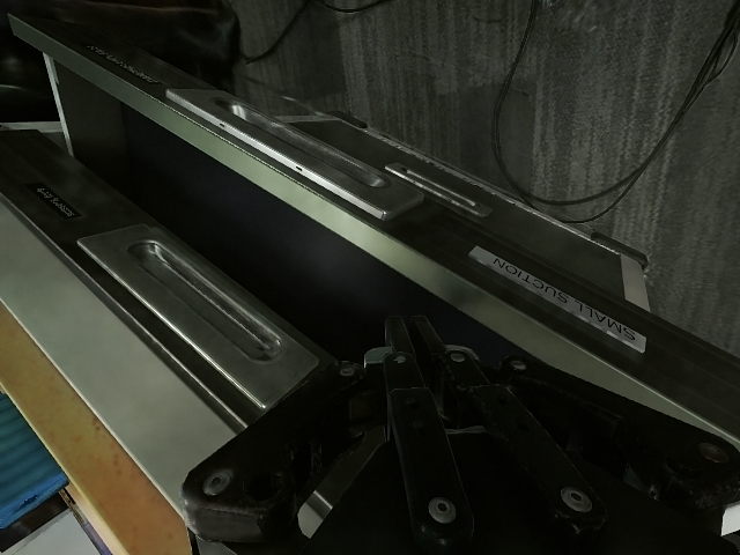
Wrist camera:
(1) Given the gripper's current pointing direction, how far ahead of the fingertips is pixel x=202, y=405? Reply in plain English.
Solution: That'd be 21 mm.
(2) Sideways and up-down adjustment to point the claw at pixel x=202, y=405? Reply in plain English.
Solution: About 110 mm to the left and 48 mm down.
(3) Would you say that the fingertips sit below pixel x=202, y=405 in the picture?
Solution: No.
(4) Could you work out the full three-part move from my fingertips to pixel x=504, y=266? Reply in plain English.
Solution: 56 mm to the right, 30 mm up and 18 mm forward in the hand's frame.
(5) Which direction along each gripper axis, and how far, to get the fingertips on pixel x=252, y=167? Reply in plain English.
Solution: The TCP reaches pixel x=252, y=167 after a tool-frame translation of 84 mm to the left, 81 mm up and 79 mm forward.
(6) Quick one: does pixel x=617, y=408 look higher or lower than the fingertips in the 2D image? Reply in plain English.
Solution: Pixel x=617, y=408 is lower in the 2D image.
